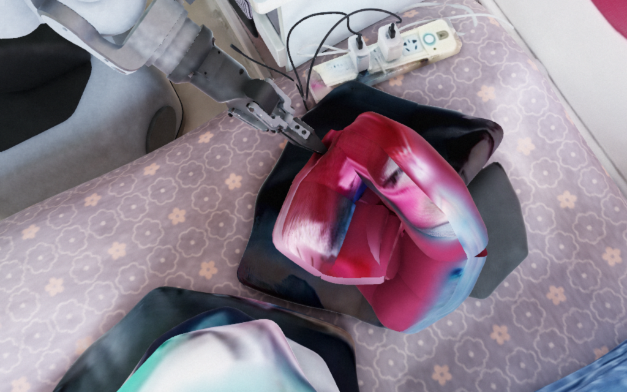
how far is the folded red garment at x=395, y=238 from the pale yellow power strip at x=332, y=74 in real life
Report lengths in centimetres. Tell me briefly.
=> About 33.5 cm apart.
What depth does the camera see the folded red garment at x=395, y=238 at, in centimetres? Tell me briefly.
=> I'd say 63.2 cm.
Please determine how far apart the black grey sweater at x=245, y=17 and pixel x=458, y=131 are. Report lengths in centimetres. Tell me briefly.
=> I get 33.8 cm.
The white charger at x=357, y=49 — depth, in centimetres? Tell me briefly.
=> Approximately 82.9 cm.
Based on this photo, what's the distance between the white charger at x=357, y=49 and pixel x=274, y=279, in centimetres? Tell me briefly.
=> Close to 35.2 cm.
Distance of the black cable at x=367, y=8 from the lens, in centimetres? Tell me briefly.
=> 76.4 cm, roughly.
